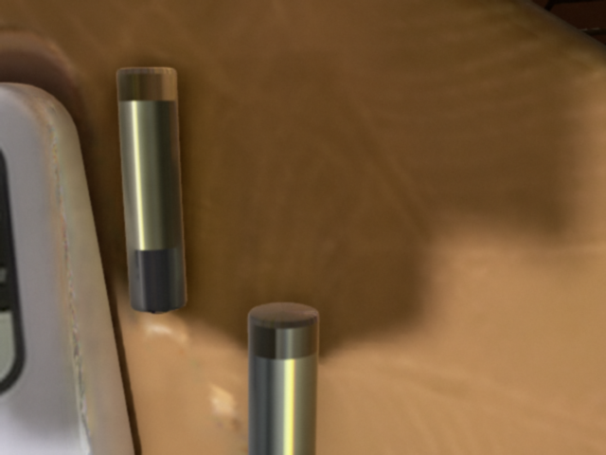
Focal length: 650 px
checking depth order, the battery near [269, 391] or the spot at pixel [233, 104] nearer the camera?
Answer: battery near [269, 391]
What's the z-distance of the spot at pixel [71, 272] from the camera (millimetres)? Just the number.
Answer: 109
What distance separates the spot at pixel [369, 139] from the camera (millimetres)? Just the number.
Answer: 120
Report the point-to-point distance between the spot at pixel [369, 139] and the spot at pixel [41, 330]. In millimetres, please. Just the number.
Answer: 66
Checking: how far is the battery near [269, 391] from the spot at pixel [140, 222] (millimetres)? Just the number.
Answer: 41
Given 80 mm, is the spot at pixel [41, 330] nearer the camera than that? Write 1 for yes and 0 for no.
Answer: 0
